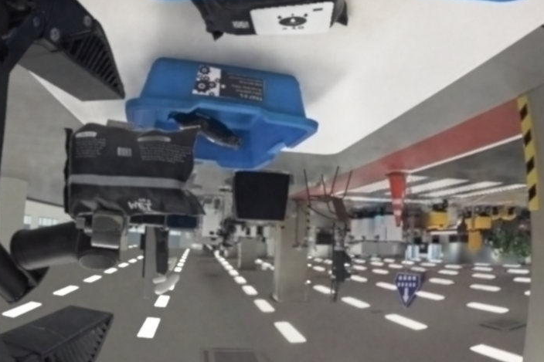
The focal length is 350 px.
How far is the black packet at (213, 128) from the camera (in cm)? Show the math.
Actual size ≈ 12.0 cm
Edge pixels: (175, 113), (242, 140)
Apparent size = √((242 - 175)² + (140 - 113)²) = 72 px
Distance from the camera = focal length × actual size / apparent size = 350 × 12.0 / 72 = 58.3 cm
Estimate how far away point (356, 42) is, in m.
0.36
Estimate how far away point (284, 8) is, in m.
0.25
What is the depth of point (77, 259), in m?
0.51
